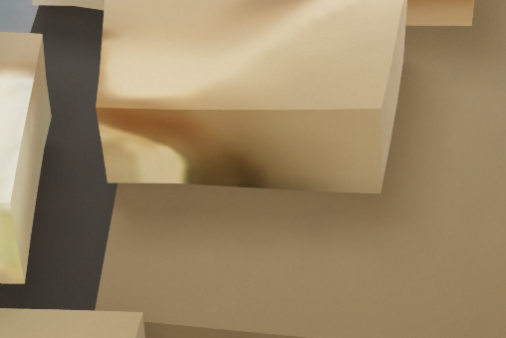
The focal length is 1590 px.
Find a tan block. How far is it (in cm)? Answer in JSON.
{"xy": [249, 56], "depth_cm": 55.7}
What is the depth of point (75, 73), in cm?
65.6
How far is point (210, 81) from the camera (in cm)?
54.7
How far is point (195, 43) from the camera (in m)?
0.564
